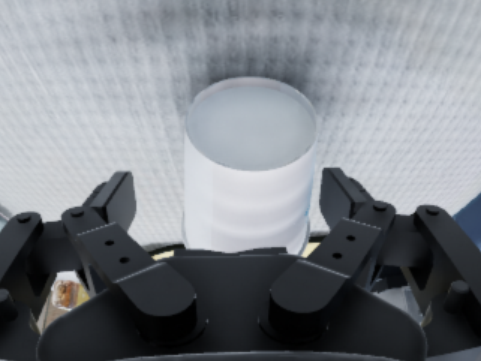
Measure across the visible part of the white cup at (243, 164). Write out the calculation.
True span: about 5.0 cm
Endpoints: (184, 162), (314, 167)
Span in the image = sqrt((314 - 184)^2 + (167 - 162)^2) = 130 px
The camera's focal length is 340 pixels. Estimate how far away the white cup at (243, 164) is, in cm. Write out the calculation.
Depth = focal length * true span / span in the image = 340 * 5.0 / 130 = 13.1 cm
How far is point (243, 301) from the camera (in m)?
0.07
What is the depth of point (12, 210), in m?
0.29
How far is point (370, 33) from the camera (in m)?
0.12
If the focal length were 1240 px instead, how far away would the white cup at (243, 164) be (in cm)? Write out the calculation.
Depth = focal length * true span / span in the image = 1240 * 5.0 / 130 = 47.7 cm
